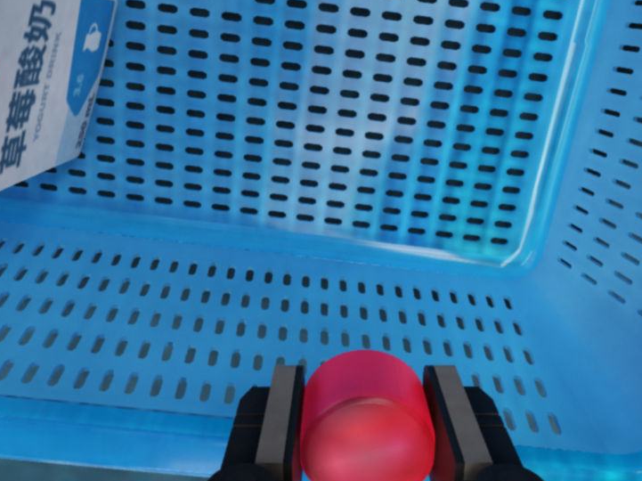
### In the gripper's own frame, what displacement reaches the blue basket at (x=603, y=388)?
right by 3.3 inches, down by 1.2 inches, forward by 2.4 inches

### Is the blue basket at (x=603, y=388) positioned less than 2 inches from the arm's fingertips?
no

